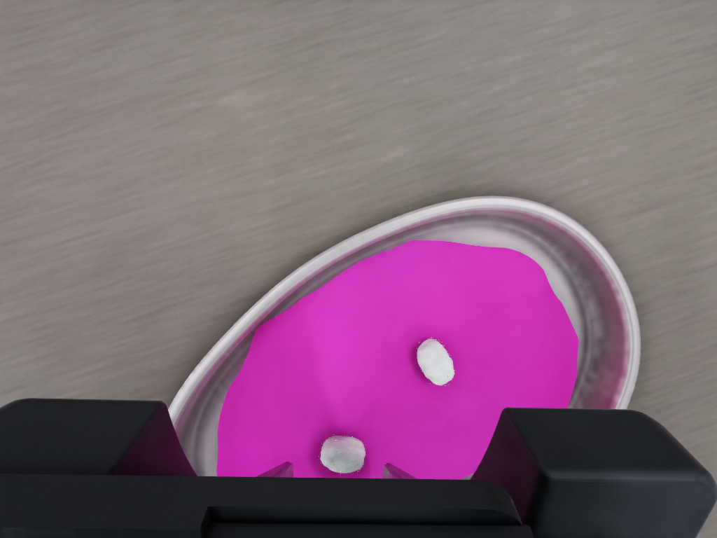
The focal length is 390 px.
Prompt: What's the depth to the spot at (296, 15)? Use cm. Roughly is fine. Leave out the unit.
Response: 16

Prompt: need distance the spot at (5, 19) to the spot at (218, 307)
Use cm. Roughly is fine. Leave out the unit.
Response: 14

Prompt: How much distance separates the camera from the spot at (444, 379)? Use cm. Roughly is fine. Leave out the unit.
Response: 15

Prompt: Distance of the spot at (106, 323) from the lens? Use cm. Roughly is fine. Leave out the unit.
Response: 16

